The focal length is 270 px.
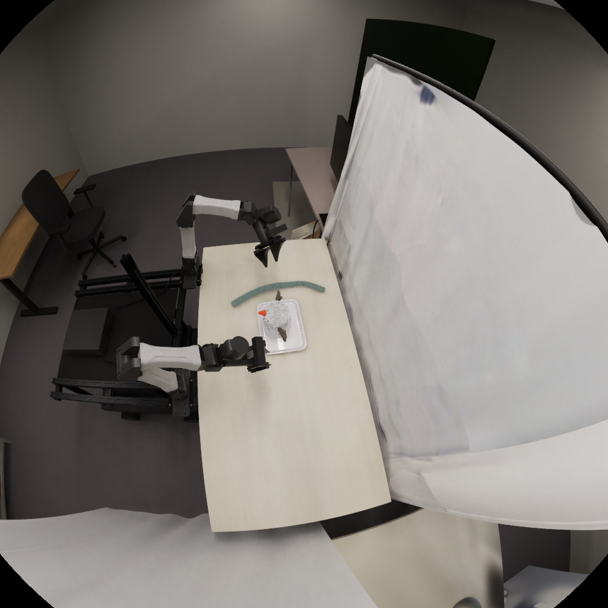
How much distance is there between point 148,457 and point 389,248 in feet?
6.230

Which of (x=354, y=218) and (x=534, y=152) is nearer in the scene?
(x=534, y=152)

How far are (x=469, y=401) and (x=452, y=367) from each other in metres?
0.098

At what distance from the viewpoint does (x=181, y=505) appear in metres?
1.287

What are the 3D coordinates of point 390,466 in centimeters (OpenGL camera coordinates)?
(35.2, -65.8, -92.5)

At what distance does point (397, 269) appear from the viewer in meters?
0.832

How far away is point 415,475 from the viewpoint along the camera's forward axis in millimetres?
708

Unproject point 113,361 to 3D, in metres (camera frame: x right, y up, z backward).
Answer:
(-0.901, -0.273, -1.041)

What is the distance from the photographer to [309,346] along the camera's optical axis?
117.8cm

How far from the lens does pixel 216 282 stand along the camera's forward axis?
131.8 centimetres

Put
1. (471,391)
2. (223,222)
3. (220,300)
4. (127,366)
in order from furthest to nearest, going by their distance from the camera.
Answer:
1. (223,222)
2. (220,300)
3. (127,366)
4. (471,391)

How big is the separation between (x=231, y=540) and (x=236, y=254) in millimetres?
1411

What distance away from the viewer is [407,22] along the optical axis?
1051 mm

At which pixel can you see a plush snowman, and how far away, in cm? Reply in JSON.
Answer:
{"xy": [274, 310], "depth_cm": 105.1}

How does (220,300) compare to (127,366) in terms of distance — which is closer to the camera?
(127,366)

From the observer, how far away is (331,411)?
1.033 m

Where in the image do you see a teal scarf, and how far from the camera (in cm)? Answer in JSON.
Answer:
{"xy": [250, 294], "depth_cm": 127.7}

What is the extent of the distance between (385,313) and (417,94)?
717 mm

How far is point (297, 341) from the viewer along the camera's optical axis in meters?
1.182
